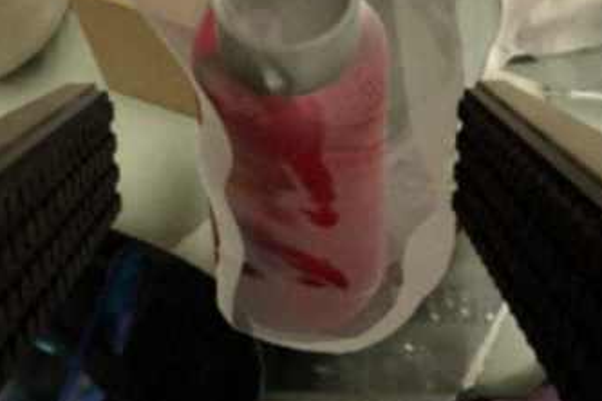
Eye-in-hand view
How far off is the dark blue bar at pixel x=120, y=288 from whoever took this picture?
22.4 cm
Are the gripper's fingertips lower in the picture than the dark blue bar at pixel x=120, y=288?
no
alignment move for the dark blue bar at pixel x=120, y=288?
left by 4.5 cm; down by 5.5 cm
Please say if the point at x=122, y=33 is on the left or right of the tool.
left
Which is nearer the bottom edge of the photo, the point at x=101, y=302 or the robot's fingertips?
the point at x=101, y=302
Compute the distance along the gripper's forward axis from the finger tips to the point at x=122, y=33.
13.8 cm
